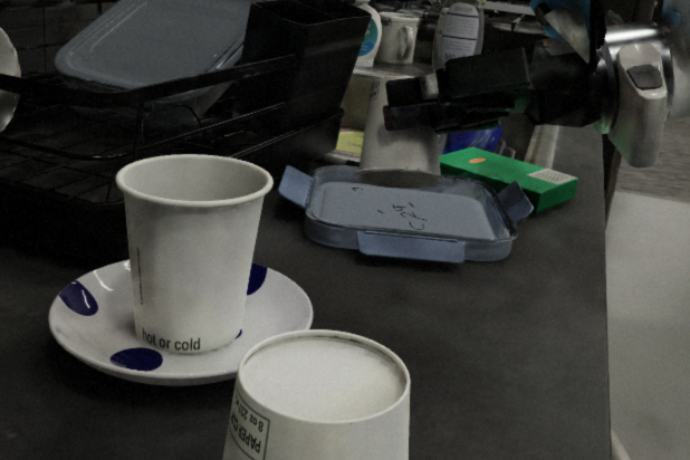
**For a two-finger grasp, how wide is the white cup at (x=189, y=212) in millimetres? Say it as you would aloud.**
sixty-four millimetres

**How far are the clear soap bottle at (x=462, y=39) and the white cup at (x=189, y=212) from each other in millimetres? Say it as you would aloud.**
one thousand forty-one millimetres

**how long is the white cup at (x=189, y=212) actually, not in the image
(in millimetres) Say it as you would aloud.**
one hundred ten millimetres

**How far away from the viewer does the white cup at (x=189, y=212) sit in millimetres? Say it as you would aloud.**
three hundred seventy millimetres

